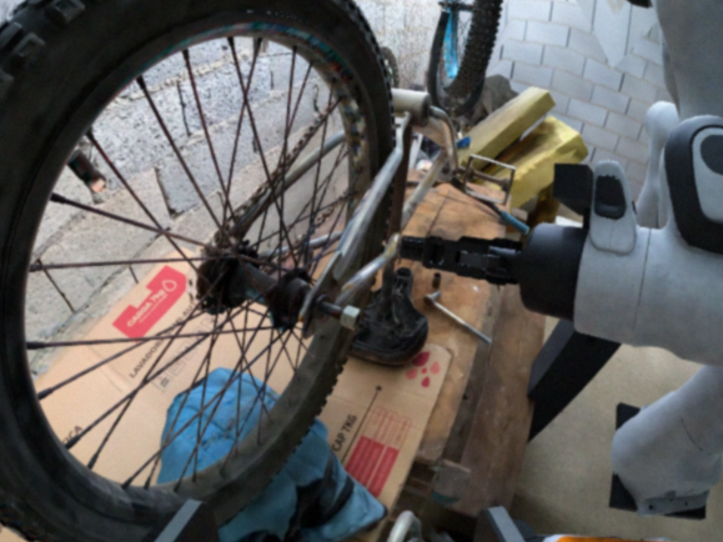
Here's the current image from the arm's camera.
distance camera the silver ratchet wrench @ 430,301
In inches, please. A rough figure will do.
32 in, roughly.

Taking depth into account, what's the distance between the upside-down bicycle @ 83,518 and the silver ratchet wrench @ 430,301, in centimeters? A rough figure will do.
Straight line: 77 cm.

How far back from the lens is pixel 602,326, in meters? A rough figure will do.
Its depth is about 0.20 m.

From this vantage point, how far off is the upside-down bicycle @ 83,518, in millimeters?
Its depth is about 116 mm.

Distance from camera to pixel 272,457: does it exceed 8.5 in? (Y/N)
Y

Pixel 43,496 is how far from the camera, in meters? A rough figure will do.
It's about 0.09 m away.

